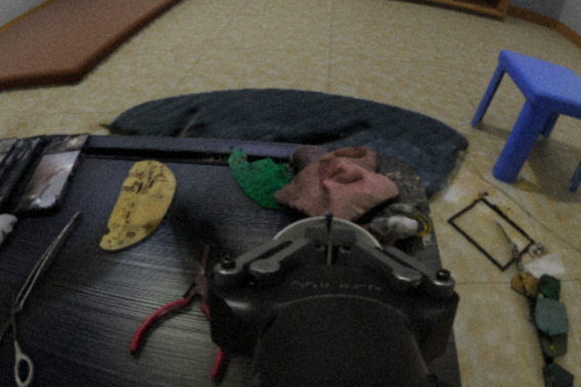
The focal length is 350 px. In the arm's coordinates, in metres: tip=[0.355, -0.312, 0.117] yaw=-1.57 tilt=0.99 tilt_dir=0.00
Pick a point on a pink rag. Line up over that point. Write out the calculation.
Pink rag: at (329, 186)
Going straight down, the gripper lands at: (320, 281)
Error right in the picture ≈ 0.003 m
Error up in the picture ≈ 0.085 m
Picture right, in the arm's axes = (cos(yaw), sin(yaw)) = (cos(-1.57), sin(-1.57)) = (0.001, -1.000)
Picture up, in the arm's axes = (-sin(yaw), cos(yaw)) = (1.000, 0.001)
Move = error right × picture right + error up × picture up = 0.003 × (0.001, -1.000) + 0.085 × (1.000, 0.001) = (0.085, -0.003) m
Goal = tip + move = (0.355, -0.312) + (0.085, -0.003) = (0.440, -0.315) m
Distance to move = √(0.085² + (-0.003)²) = 0.085 m
Already lined up (within 0.02 m)? 0.085 ≥ 0.02, so no
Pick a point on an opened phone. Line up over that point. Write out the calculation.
Opened phone: at (33, 201)
Going straight down, the gripper lands at: (320, 281)
Error right in the picture ≈ -0.354 m
Error up in the picture ≈ 0.060 m
Picture right, in the arm's axes = (cos(yaw), sin(yaw)) = (cos(-1.57), sin(-1.57)) = (0.001, -1.000)
Picture up, in the arm's axes = (-sin(yaw), cos(yaw)) = (1.000, 0.001)
Move = error right × picture right + error up × picture up = -0.354 × (0.001, -1.000) + 0.060 × (1.000, 0.001) = (0.060, 0.354) m
Goal = tip + move = (0.355, -0.312) + (0.060, 0.354) = (0.415, 0.042) m
Distance to move = √(0.060² + 0.354²) = 0.359 m
Already lined up (within 0.02 m)? 0.359 ≥ 0.02, so no
